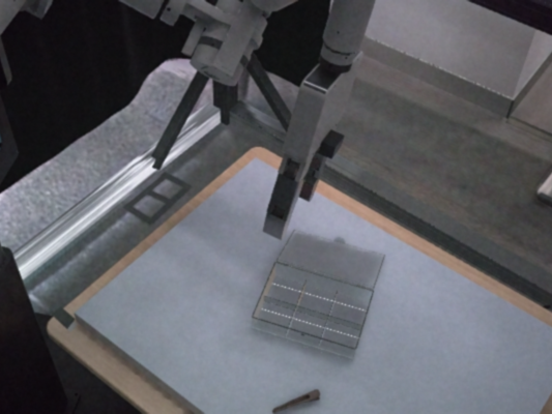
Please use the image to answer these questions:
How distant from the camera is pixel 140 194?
2343 mm

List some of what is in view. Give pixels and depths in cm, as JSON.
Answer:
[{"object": "clear divided box", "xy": [315, 324], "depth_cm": 130.6}, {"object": "brown hair clip", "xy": [307, 397], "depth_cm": 121.0}]

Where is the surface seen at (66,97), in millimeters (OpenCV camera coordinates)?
(-650, -339, 2355)

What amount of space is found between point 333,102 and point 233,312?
0.431 m

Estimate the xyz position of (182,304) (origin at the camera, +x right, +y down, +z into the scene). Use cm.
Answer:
(-16.2, 17.1, 132.5)

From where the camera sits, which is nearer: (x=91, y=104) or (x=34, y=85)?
(x=34, y=85)

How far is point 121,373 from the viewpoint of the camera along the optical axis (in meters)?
1.266

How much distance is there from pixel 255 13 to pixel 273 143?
1.285 metres

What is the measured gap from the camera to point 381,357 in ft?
4.167

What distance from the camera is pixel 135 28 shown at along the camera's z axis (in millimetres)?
2507

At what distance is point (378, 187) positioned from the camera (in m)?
2.310

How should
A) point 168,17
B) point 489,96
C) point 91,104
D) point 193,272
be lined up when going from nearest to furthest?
point 168,17
point 193,272
point 91,104
point 489,96

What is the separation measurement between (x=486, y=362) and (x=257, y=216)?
19.36 inches

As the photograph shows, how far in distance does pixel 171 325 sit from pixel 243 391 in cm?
17.5

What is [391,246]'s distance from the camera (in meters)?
1.426

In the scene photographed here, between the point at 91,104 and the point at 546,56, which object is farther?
the point at 546,56

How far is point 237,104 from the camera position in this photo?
254.1cm

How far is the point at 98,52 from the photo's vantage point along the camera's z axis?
237.6 cm
